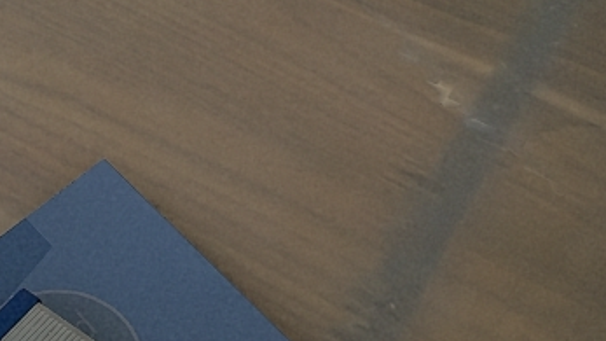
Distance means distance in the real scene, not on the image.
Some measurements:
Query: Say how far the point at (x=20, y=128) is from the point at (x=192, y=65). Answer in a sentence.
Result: I get 3.1 in.
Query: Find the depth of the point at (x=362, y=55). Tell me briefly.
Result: About 16.8 in from the camera.
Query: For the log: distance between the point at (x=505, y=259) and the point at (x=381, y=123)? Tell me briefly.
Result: Roughly 3.1 in in a straight line.
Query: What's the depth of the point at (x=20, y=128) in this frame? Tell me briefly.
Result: About 15.8 in from the camera.
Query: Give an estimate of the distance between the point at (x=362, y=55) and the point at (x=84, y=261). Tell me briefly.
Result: About 6.2 in apart.
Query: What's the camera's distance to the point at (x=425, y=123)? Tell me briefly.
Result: 16.1 in from the camera.
